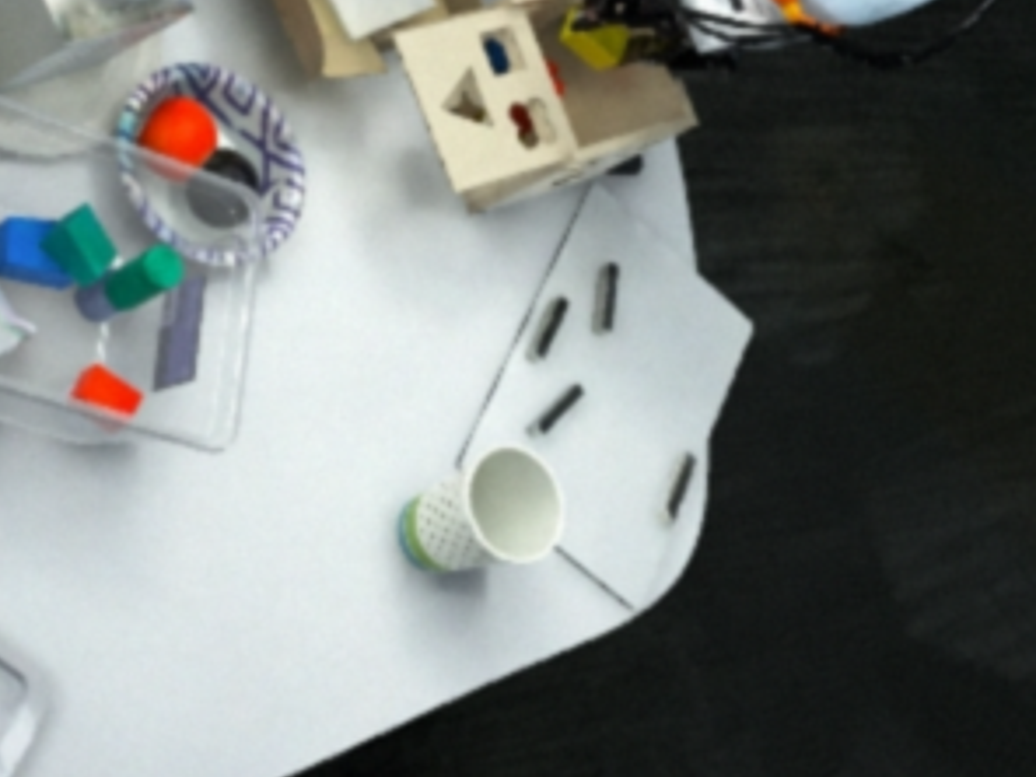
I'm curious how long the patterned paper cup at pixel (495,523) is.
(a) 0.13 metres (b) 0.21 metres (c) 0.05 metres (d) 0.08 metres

(a) 0.13 metres

